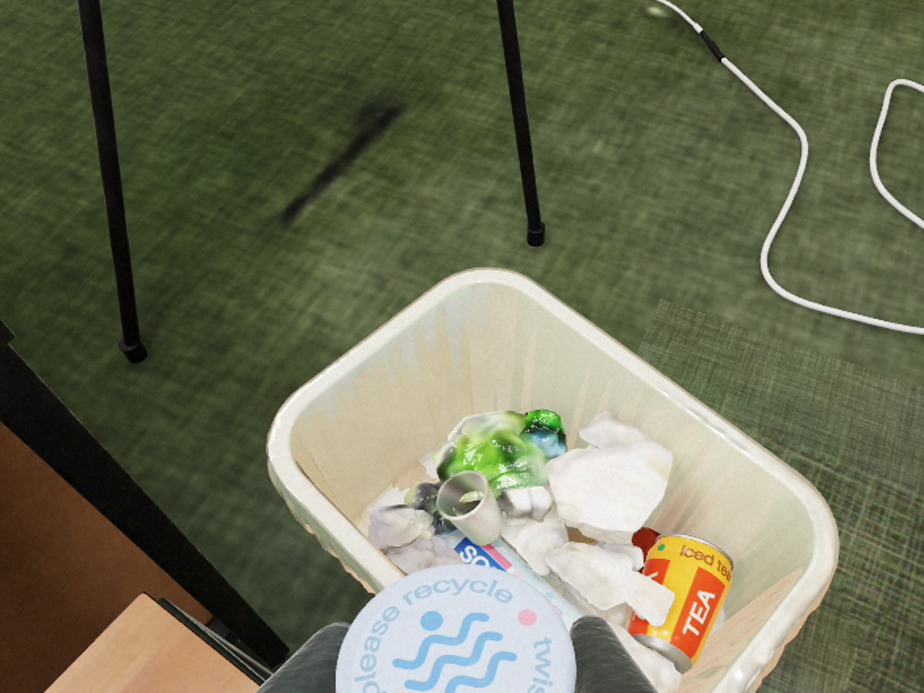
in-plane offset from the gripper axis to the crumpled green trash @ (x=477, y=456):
left: 1 centimetre; down: 9 centimetres
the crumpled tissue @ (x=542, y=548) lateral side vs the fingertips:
right
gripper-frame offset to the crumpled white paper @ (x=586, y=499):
right: 6 centimetres; down: 10 centimetres; forward: 38 centimetres
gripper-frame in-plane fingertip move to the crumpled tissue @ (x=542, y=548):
right: 3 centimetres; down: 15 centimetres
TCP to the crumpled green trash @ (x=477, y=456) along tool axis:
44 centimetres
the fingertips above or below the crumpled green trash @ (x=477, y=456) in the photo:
below
